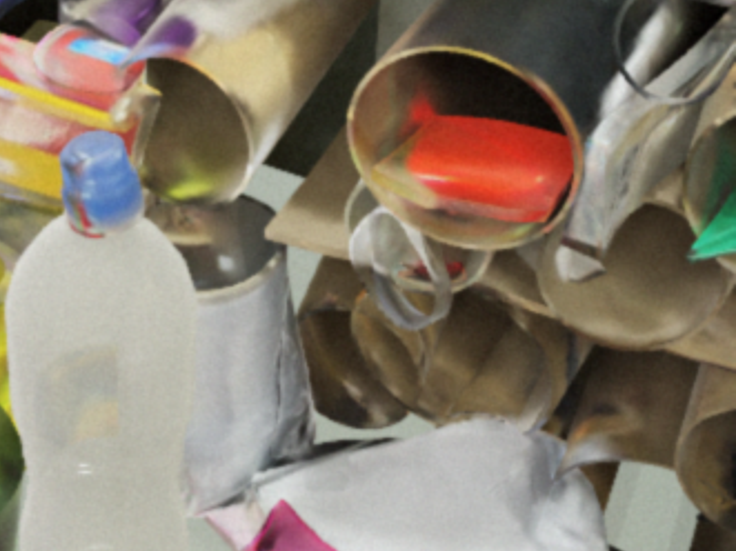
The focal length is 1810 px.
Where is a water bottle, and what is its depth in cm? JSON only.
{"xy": [116, 303], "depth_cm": 70.4}
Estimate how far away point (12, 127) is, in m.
0.80
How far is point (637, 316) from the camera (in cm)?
76.0
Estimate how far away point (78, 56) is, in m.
0.78
